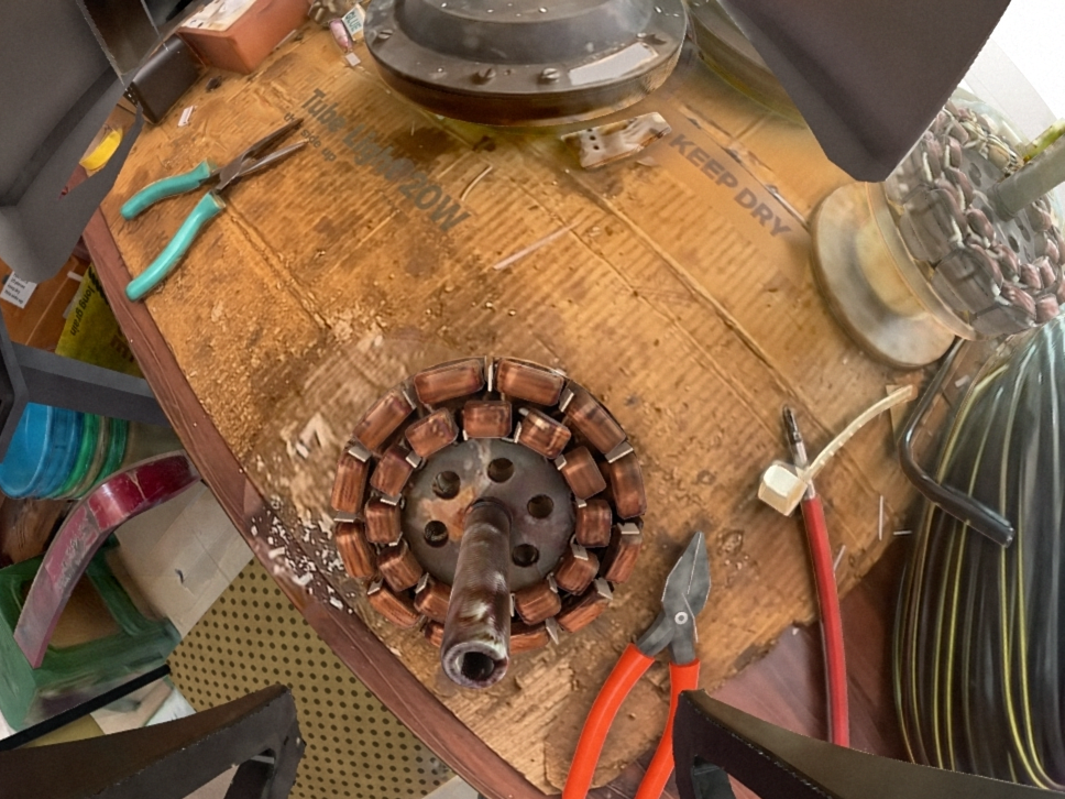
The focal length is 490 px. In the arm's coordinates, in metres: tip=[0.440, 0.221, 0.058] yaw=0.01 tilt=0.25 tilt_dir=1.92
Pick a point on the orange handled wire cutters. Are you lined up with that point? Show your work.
Orange handled wire cutters: pixel (679, 591)
Spot straight below the gripper: (494, 681)
Offset right in the image ≈ 0.076 m
Offset up in the image ≈ -0.007 m, after correcting for the viewing angle (in raw pixels, the point is above the landing spot)
Image right, in the arm's axes = (cos(yaw), sin(yaw)) = (cos(0.01), sin(0.01)) = (1.000, 0.010)
Image up, in the arm's axes = (-sin(yaw), cos(yaw)) = (-0.010, 1.000)
Move = offset right × image right + offset up × image up = 0.076 × (1.000, 0.010) + (-0.007) × (-0.010, 1.000) = (0.076, -0.006) m
Target = tip + move = (0.440, 0.221) + (0.076, -0.006) = (0.516, 0.215) m
Length of the move = √(0.076² + (-0.006)²) = 0.076 m
Lined up (within 0.02 m)? 0.076 ≥ 0.02, so no
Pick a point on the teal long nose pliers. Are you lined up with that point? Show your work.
Teal long nose pliers: pixel (207, 174)
Spot straight below the gripper: (494, 681)
Offset right in the image ≈ -0.218 m
Offset up in the image ≈ 0.254 m
Image right, in the arm's axes = (cos(yaw), sin(yaw)) = (cos(0.01), sin(0.01)) = (1.000, 0.010)
Image up, in the arm's axes = (-sin(yaw), cos(yaw)) = (-0.010, 1.000)
Move = offset right × image right + offset up × image up = -0.218 × (1.000, 0.010) + 0.254 × (-0.010, 1.000) = (-0.221, 0.252) m
Target = tip + move = (0.440, 0.221) + (-0.221, 0.252) = (0.219, 0.473) m
Length of the move = √((-0.221)² + 0.252²) = 0.335 m
Lined up (within 0.02 m)? 0.335 ≥ 0.02, so no
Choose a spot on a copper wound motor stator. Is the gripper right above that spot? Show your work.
Copper wound motor stator: pixel (472, 568)
Spot straight below the gripper: (494, 681)
Offset right in the image ≈ -0.010 m
Offset up in the image ≈ 0.023 m
Image right, in the arm's axes = (cos(yaw), sin(yaw)) = (cos(0.01), sin(0.01)) = (1.000, 0.010)
Image up, in the arm's axes = (-sin(yaw), cos(yaw)) = (-0.010, 1.000)
Move = offset right × image right + offset up × image up = -0.010 × (1.000, 0.010) + 0.023 × (-0.010, 1.000) = (-0.010, 0.023) m
Target = tip + move = (0.440, 0.221) + (-0.010, 0.023) = (0.430, 0.244) m
Length of the move = √((-0.010)² + 0.023²) = 0.025 m
Lined up (within 0.02 m)? 0.025 ≥ 0.02, so no
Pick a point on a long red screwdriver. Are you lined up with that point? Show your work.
Long red screwdriver: pixel (829, 590)
Spot straight below the gripper: (494, 681)
Offset right in the image ≈ 0.164 m
Offset up in the image ≈ -0.015 m, after correcting for the viewing angle (in raw pixels, the point is above the landing spot)
Image right, in the arm's axes = (cos(yaw), sin(yaw)) = (cos(0.01), sin(0.01)) = (1.000, 0.010)
Image up, in the arm's axes = (-sin(yaw), cos(yaw)) = (-0.010, 1.000)
Move = offset right × image right + offset up × image up = 0.164 × (1.000, 0.010) + (-0.015) × (-0.010, 1.000) = (0.164, -0.013) m
Target = tip + move = (0.440, 0.221) + (0.164, -0.013) = (0.604, 0.208) m
Length of the move = √(0.164² + (-0.013)²) = 0.165 m
Lined up (within 0.02 m)? 0.165 ≥ 0.02, so no
